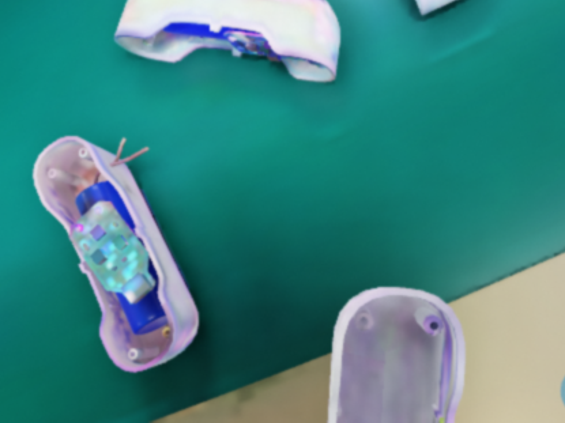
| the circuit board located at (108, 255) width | 21 millimetres |
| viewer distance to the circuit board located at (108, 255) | 248 millimetres |
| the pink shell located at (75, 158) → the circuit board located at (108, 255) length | 46 millimetres |
